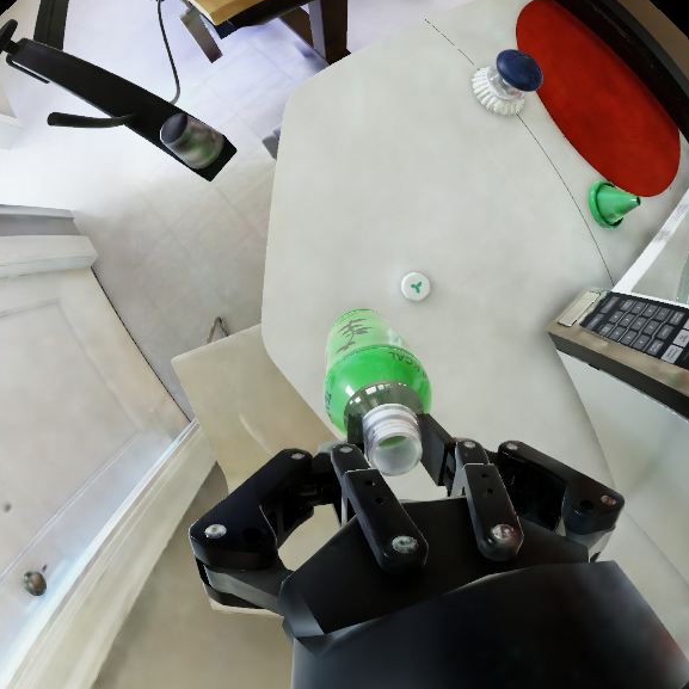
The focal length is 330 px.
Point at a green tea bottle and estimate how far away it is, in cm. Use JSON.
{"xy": [397, 394], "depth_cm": 16.7}
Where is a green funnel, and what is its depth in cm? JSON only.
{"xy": [608, 202], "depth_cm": 29.1}
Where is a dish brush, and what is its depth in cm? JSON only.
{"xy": [509, 96], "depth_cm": 25.5}
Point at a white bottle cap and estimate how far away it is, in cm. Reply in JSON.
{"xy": [411, 282], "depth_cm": 34.9}
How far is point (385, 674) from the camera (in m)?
0.029
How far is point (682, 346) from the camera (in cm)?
16.4
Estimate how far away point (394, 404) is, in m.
0.159
